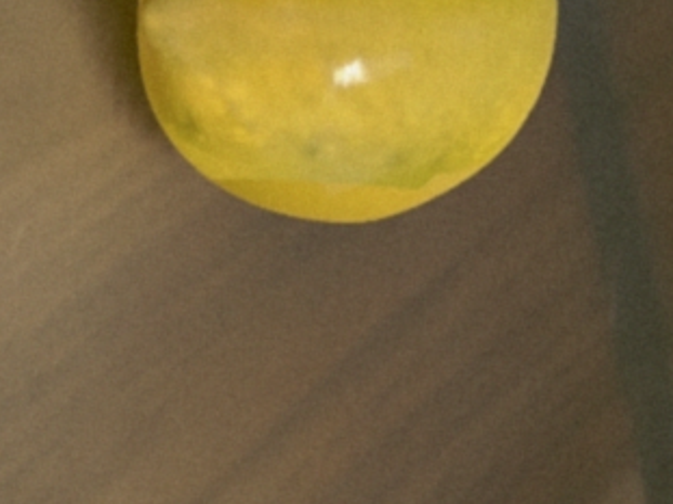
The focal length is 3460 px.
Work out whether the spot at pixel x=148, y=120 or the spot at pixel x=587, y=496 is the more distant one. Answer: The spot at pixel x=587, y=496.
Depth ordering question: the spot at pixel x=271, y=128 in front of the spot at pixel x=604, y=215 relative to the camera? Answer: Yes.
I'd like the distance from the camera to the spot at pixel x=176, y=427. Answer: 22.1 inches.
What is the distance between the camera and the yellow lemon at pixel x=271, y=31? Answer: 20.2 inches.
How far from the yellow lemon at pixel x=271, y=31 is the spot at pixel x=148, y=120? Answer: 1.8 inches.
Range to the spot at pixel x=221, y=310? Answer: 22.5 inches.
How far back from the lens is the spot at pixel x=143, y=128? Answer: 21.8 inches.
